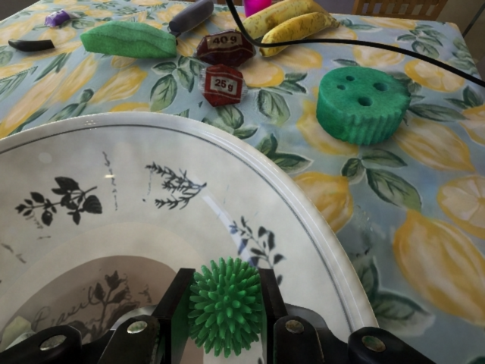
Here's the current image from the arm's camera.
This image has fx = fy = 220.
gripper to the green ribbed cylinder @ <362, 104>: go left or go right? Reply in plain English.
Compared with the jaws, the green ribbed cylinder @ <362, 104> is off to the right.

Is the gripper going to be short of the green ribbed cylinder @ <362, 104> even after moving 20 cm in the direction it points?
No.

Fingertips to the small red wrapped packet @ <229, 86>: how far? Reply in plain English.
The small red wrapped packet @ <229, 86> is located 25.3 cm from the end effector's fingertips.

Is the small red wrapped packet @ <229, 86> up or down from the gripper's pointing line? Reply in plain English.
In gripper coordinates, the vertical direction toward the small red wrapped packet @ <229, 86> is up.

